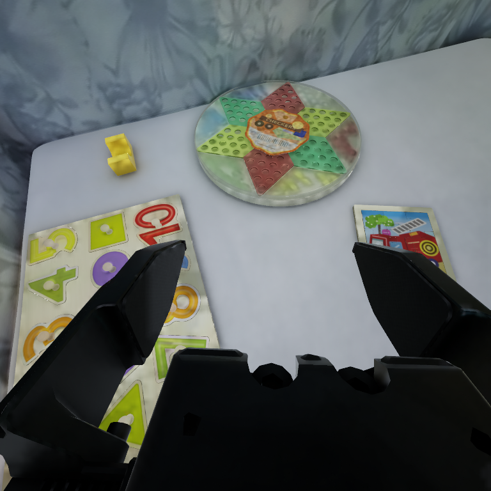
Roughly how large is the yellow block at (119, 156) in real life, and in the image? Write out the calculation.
True size ≈ 6.6 cm
Edge pixels: (116, 135), (123, 174)
Apparent size = √((123 - 116)² + (174 - 135)²) = 40 px
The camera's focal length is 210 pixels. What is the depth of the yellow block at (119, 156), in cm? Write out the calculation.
Depth = focal length · true size / apparent size = 210 · 6.6 / 40 = 34.6 cm
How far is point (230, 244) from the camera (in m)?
0.29
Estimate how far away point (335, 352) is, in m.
0.24
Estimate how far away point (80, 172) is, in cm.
35.6
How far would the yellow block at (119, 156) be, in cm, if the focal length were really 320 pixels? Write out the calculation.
Depth = focal length · true size / apparent size = 320 · 6.6 / 40 = 52.8 cm
